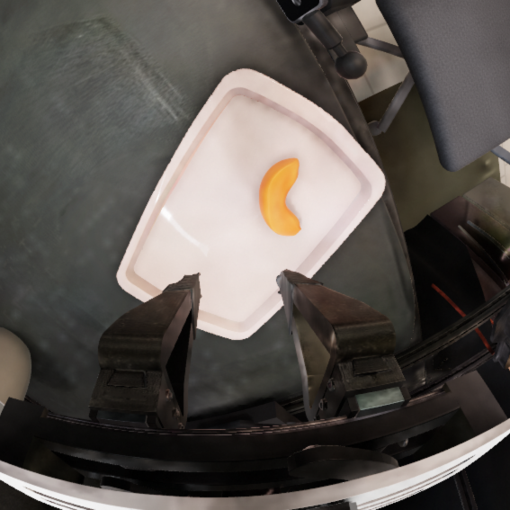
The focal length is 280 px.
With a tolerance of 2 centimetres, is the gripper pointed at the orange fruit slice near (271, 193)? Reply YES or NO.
NO
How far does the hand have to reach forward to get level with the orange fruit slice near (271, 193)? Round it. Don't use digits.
six centimetres
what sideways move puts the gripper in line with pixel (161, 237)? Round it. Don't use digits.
left six centimetres
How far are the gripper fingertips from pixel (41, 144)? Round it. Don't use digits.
twenty centimetres
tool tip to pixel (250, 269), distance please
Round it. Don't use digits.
ten centimetres
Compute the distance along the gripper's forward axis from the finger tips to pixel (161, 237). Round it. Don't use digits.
eight centimetres
